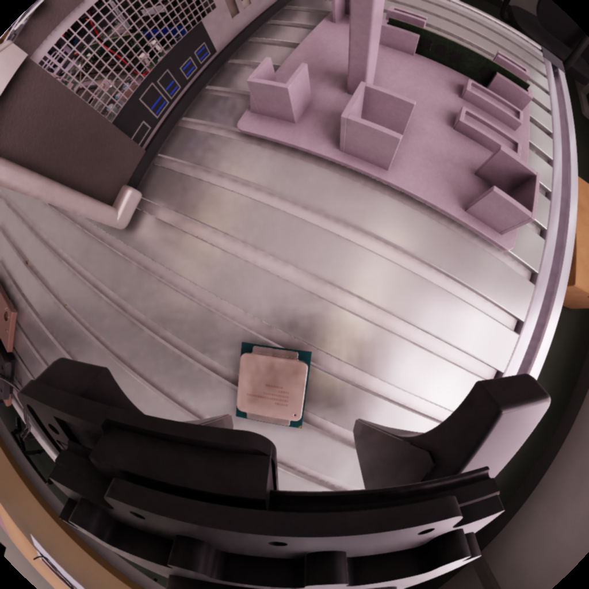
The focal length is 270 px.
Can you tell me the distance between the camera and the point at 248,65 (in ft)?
0.627

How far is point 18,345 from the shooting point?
0.208 meters

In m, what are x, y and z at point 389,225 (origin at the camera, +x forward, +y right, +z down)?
(0.162, 0.061, -0.044)

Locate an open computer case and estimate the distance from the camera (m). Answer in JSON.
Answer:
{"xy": [48, 127], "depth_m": 0.084}

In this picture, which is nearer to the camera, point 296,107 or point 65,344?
point 296,107

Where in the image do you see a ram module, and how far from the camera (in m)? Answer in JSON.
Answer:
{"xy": [436, 49], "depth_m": 0.141}

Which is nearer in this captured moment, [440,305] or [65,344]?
[440,305]

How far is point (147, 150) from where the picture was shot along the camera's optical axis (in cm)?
16.8

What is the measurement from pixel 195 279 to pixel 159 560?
16.8 cm

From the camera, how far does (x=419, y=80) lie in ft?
0.515

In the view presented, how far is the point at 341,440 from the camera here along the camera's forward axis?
161 millimetres

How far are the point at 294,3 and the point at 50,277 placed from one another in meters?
0.412

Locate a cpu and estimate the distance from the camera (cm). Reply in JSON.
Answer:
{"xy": [269, 374], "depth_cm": 16.2}

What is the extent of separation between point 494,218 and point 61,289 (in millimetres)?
367

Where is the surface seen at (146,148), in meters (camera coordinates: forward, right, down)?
(0.168, -0.115, -0.114)

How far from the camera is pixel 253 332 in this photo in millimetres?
171

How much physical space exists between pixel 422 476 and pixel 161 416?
0.610 ft

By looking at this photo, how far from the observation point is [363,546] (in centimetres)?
2.5

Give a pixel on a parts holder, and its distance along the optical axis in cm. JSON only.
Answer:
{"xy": [323, 91], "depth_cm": 16.6}

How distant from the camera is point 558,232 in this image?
0.497 ft

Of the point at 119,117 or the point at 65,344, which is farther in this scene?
the point at 65,344
